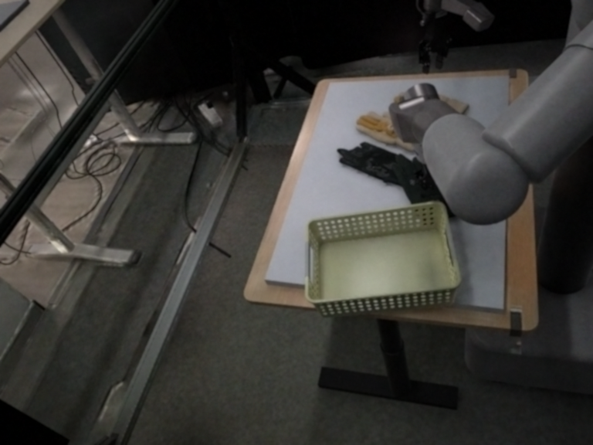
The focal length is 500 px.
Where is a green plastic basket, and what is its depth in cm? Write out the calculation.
Pixel: (413, 283)
Edge pixels: (305, 267), (456, 252)
Size in the image = sqrt((456 - 305)^2 + (267 - 252)^2) = 152 px
Real size ≈ 29.2 cm
Depth = focal length * real size / size in the image = 500 * 29.2 / 152 = 96.1 cm
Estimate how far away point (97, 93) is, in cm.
145.3
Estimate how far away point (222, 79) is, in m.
2.764
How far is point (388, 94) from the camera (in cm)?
140.6
